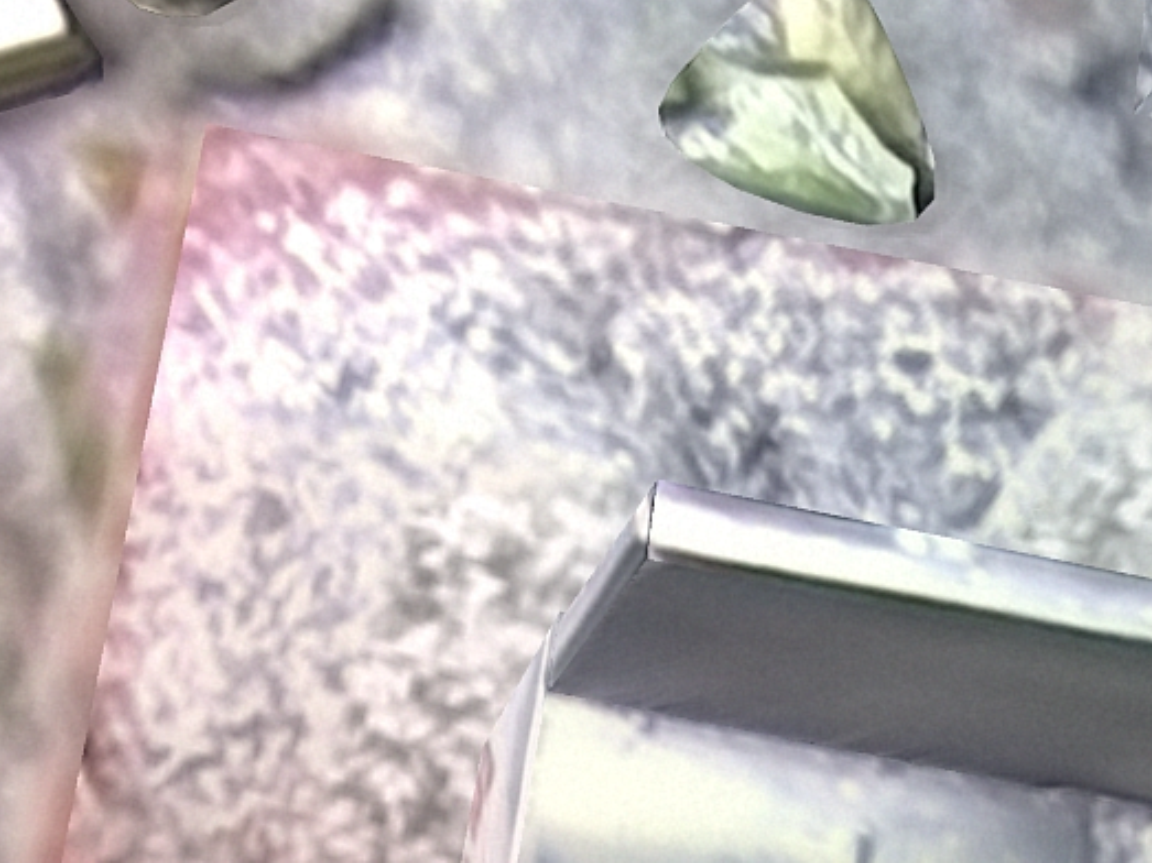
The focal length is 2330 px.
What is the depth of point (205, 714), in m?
0.44
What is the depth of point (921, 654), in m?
0.31
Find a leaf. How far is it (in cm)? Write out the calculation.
Position in the image: (783, 86)
Endpoints: (723, 24), (917, 217)
Size in the image = √((917 − 723)² + (217 − 24)²) = 274 px
Physical size ≈ 6.1 cm
Depth = focal length × physical size ÷ size in the image = 2330 × 6.1 ÷ 274 = 51.9 cm
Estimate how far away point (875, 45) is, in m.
0.52
